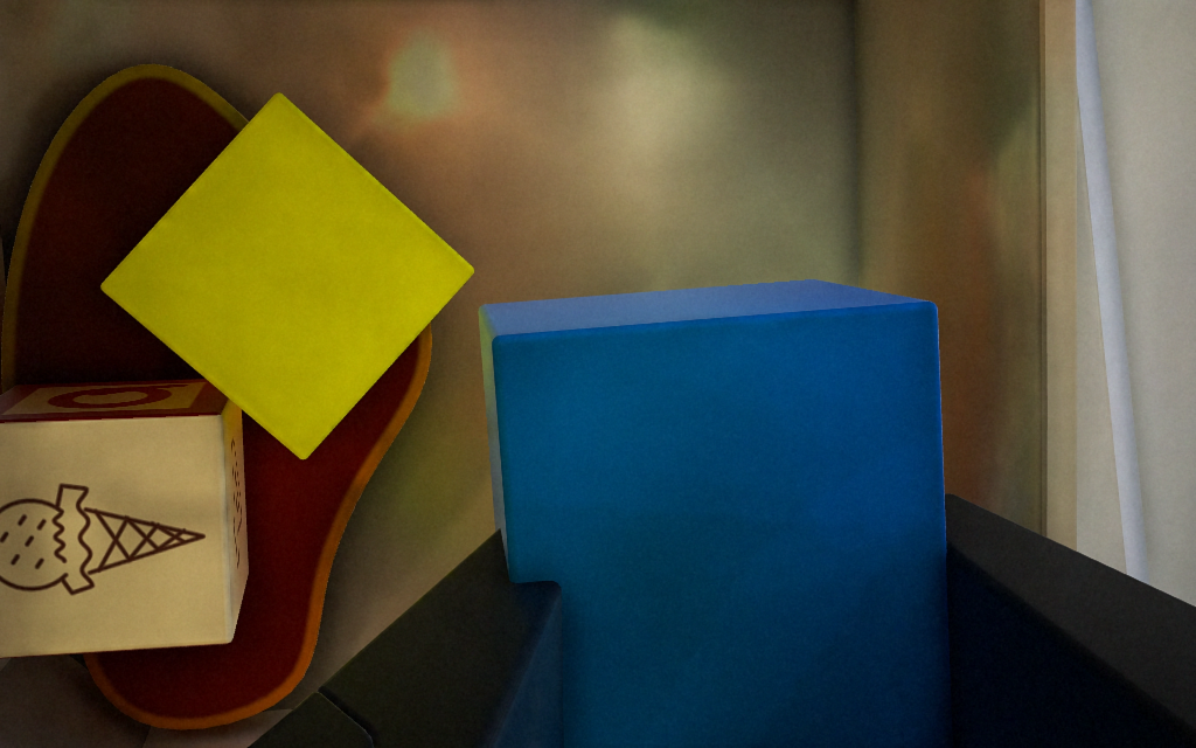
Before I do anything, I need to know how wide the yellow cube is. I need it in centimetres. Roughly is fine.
3 centimetres
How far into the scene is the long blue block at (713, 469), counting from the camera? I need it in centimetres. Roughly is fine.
9 centimetres
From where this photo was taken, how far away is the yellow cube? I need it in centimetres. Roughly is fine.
15 centimetres
